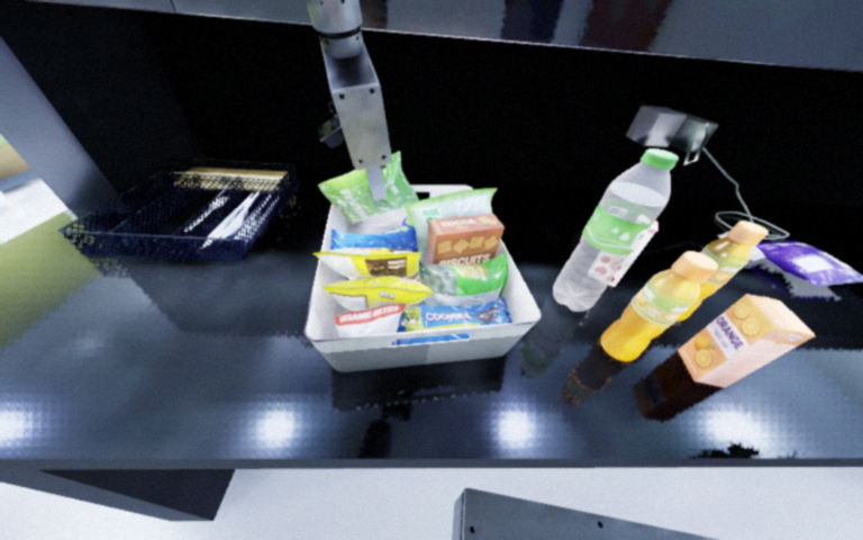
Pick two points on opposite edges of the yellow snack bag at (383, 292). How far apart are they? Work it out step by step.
Actual size ~ 11.4 cm
Edge pixels: (330, 295), (431, 290)
Size in the image = sqrt((431 - 330)**2 + (295 - 290)**2) = 101 px
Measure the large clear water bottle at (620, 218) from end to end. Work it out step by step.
Actual size ~ 21.2 cm
Edge pixels: (561, 303), (657, 167)
Size in the image = sqrt((657 - 561)**2 + (303 - 167)**2) = 166 px
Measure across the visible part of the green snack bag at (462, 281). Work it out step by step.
Actual size ~ 5.2 cm
Edge pixels: (460, 265), (466, 305)
Size in the image = sqrt((466 - 460)**2 + (305 - 265)**2) = 40 px
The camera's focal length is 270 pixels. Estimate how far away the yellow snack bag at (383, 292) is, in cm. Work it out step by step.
Depth = focal length * actual size / size in the image = 270 * 11.4 / 101 = 30.5 cm
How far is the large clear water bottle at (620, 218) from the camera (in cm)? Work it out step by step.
Depth = focal length * actual size / size in the image = 270 * 21.2 / 166 = 34.5 cm
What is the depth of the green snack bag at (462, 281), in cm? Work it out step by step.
Depth = focal length * actual size / size in the image = 270 * 5.2 / 40 = 35.1 cm
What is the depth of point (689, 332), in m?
0.423
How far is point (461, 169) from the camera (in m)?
0.754
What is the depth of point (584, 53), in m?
0.590
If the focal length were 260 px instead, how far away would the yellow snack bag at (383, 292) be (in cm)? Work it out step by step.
Depth = focal length * actual size / size in the image = 260 * 11.4 / 101 = 29.3 cm
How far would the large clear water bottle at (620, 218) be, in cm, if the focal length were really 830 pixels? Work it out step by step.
Depth = focal length * actual size / size in the image = 830 * 21.2 / 166 = 106.0 cm
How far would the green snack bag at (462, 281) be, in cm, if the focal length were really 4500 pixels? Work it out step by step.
Depth = focal length * actual size / size in the image = 4500 * 5.2 / 40 = 585.0 cm
